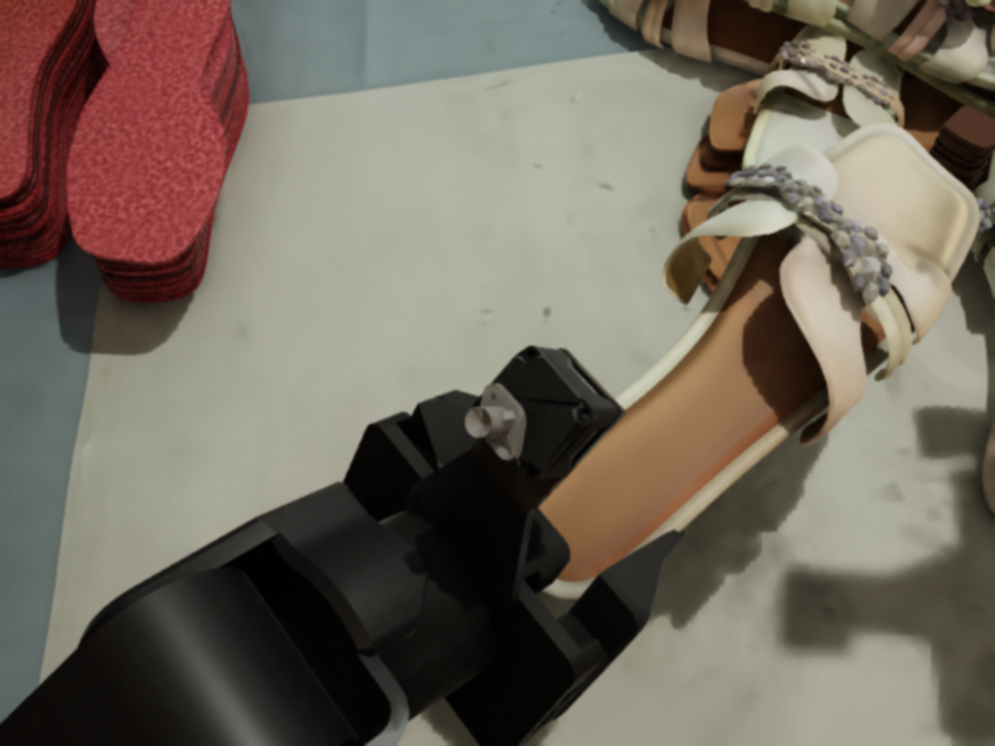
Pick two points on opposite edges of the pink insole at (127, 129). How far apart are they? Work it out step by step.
Real size ≈ 8.1 cm
Edge pixels: (77, 127), (217, 134)
Size in the image = √((217 - 77)² + (134 - 127)²) = 140 px
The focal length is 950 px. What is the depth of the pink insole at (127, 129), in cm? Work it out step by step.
Depth = focal length · real size / size in the image = 950 · 8.1 / 140 = 55.0 cm
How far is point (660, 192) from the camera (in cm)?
57.9
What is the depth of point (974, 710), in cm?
42.0
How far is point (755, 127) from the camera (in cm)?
54.7
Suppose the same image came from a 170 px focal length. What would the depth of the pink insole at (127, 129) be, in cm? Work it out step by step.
Depth = focal length · real size / size in the image = 170 · 8.1 / 140 = 9.8 cm
